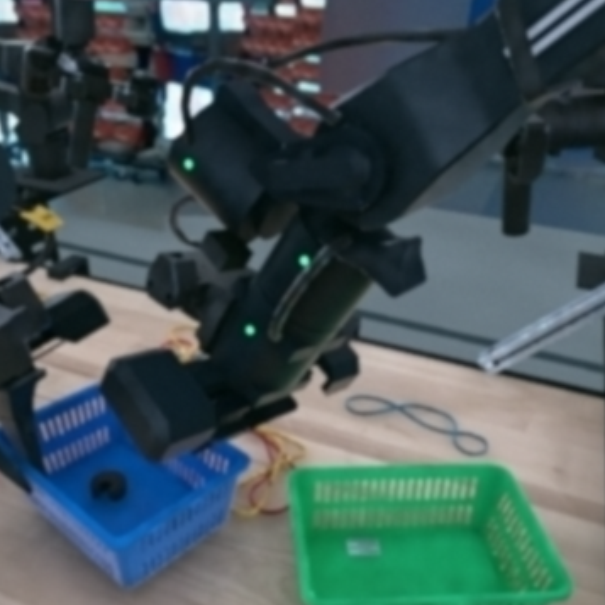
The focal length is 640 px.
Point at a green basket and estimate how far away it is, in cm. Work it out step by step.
Location: (419, 592)
Opposite edges: (296, 556), (552, 545)
Size in the image = √((552 − 296)² + (556 − 545)²) = 256 px
Actual size ≈ 15.6 cm
Depth = focal length × actual size ÷ size in the image = 640 × 15.6 ÷ 256 = 39.0 cm
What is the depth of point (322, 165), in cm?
27.4
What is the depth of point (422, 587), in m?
0.426
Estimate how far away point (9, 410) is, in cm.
39.7
